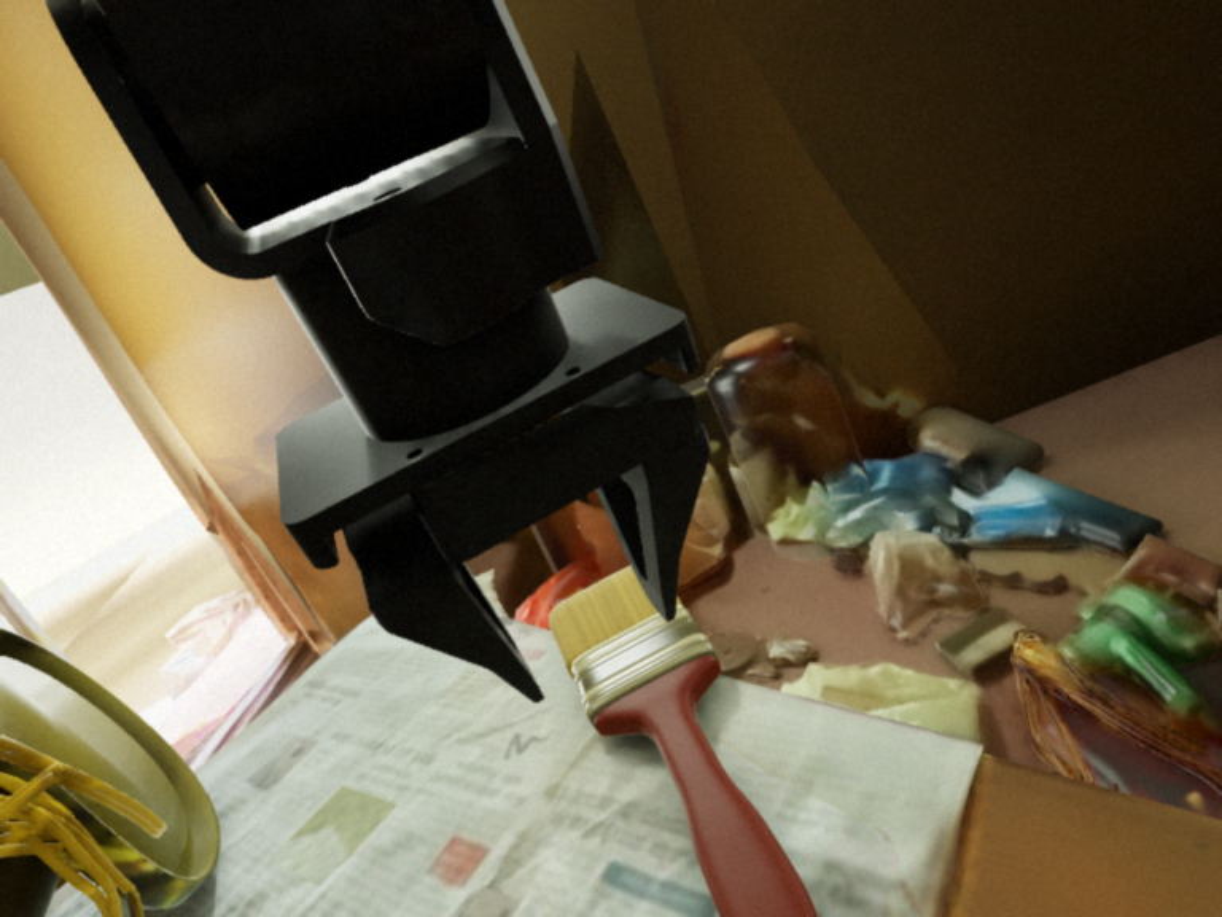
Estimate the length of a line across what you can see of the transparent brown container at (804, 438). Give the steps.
Actual span ≈ 26.1 cm
Edges: (738, 462), (849, 422)
Apparent span = √((849 − 738)² + (462 − 422)²) = 118 px
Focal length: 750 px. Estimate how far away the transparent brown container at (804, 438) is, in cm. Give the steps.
Distance = focal length × actual span / apparent span = 750 × 26.1 / 118 = 165.9 cm
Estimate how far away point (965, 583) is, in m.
1.374
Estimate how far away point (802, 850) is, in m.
0.208
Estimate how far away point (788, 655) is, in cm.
145.2
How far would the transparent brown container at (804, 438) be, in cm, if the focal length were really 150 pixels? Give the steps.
Distance = focal length × actual span / apparent span = 150 × 26.1 / 118 = 33.2 cm
